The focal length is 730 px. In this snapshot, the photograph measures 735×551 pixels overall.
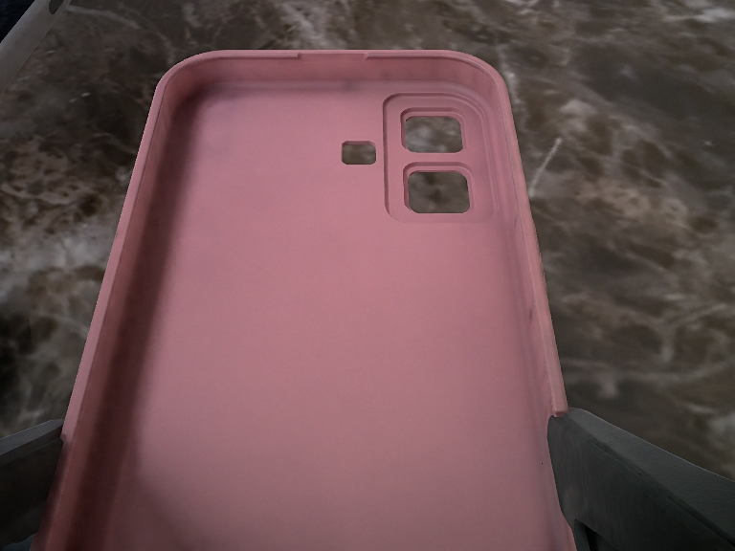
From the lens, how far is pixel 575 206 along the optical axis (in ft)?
0.661

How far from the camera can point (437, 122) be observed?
221 millimetres

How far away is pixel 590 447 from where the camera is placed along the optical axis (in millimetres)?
91

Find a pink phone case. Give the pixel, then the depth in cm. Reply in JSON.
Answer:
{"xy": [345, 364], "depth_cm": 12.2}

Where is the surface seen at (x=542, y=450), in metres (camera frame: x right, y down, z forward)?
(0.027, 0.027, 0.112)

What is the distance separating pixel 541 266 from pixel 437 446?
0.117ft

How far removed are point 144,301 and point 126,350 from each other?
0.034 ft

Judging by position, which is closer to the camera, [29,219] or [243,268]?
[243,268]

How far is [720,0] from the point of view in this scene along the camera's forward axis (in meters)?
0.265

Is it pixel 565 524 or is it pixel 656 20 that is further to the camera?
pixel 656 20

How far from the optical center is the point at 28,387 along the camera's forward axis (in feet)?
0.538

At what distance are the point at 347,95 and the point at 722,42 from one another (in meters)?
0.157

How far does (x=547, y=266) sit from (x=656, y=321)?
0.030 metres

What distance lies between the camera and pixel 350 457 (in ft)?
0.366

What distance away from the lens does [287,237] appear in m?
0.139

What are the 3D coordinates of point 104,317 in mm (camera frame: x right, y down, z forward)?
(-42, 7, 117)

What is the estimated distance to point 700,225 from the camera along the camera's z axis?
198mm

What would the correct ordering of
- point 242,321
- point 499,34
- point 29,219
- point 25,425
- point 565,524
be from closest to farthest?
point 565,524 → point 242,321 → point 25,425 → point 29,219 → point 499,34
